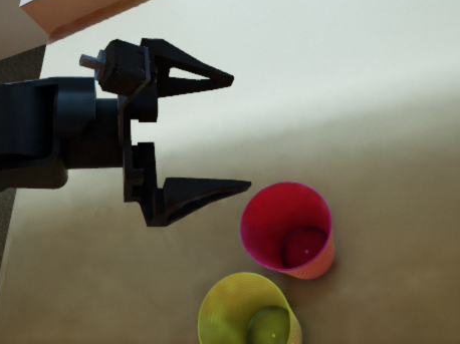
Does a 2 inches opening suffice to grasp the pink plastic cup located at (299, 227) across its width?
no
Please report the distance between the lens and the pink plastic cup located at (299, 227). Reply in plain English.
The camera is 16.7 inches from the pink plastic cup located at (299, 227).
